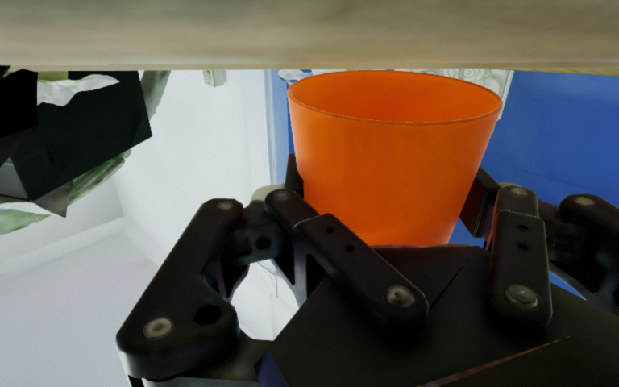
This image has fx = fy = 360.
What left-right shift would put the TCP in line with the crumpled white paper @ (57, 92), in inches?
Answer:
9.2in to the left
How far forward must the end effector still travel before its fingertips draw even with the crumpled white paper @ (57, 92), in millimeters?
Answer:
approx. 148mm
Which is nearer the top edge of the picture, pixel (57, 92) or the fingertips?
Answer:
pixel (57, 92)
